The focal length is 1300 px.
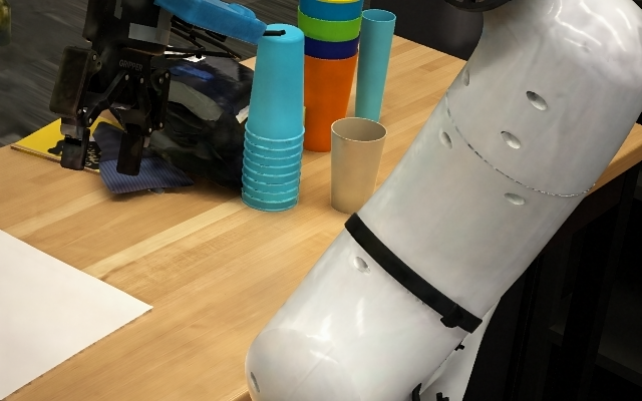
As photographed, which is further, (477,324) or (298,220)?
(298,220)

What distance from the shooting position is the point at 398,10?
8.172ft

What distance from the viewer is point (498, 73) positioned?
761mm

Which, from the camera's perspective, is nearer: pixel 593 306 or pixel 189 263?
pixel 189 263

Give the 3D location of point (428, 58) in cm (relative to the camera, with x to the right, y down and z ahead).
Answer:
(18.2, -24.0, 219.4)

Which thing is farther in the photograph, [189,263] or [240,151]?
[240,151]

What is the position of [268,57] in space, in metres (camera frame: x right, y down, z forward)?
(-0.064, -0.175, 1.585)

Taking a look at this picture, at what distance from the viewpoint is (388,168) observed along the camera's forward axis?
1812 millimetres

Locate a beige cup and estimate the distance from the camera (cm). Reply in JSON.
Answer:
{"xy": [347, 171], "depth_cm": 165.2}

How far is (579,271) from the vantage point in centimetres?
211.9

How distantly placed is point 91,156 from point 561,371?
3.021 feet

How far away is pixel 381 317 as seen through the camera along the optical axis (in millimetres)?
830

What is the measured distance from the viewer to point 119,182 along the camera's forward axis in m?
1.667

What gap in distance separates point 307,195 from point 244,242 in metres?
0.154

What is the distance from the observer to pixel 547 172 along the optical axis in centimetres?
76.8

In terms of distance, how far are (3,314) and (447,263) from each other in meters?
0.736

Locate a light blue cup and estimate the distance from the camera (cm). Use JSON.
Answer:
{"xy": [277, 66], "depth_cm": 158.5}

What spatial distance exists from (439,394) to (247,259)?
65.7 cm

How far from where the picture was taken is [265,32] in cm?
121.9
